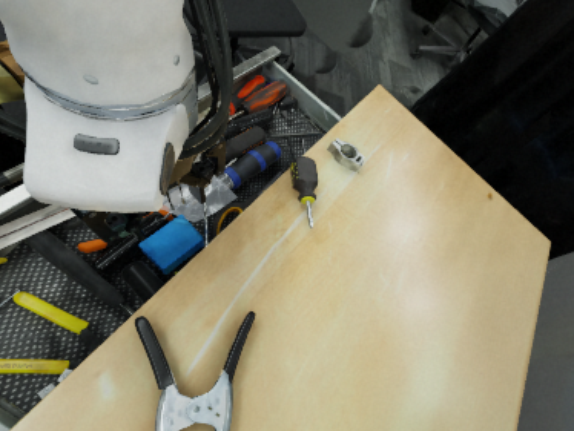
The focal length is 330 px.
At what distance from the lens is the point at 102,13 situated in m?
0.163

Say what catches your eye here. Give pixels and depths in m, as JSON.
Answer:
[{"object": "silver black spring clamp", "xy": [207, 404], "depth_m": 0.283}, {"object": "blue block", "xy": [155, 247], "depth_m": 0.456}, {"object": "drawer liner mat", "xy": [40, 275], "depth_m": 0.441}]

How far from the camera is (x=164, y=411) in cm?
27.6

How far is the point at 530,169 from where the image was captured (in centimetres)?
133.9

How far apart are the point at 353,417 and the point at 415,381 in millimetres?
92

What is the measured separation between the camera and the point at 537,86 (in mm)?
1275

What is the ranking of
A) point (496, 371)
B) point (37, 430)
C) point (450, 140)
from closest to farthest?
point (37, 430), point (496, 371), point (450, 140)

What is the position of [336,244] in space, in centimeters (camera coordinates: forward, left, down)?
(42.0, -7.4, 4.0)

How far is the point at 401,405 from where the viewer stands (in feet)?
1.124

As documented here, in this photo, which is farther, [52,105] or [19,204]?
[19,204]

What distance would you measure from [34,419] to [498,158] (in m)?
1.807

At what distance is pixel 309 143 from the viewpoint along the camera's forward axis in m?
0.651

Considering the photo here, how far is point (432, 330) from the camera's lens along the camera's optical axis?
1.302 ft

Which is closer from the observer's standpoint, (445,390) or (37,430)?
(37,430)

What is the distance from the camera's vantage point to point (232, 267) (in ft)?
1.220

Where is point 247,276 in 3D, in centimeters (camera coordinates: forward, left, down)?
(37.1, 3.3, 7.0)

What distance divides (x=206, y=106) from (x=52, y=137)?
1.396 ft

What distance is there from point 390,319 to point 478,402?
16.1 cm
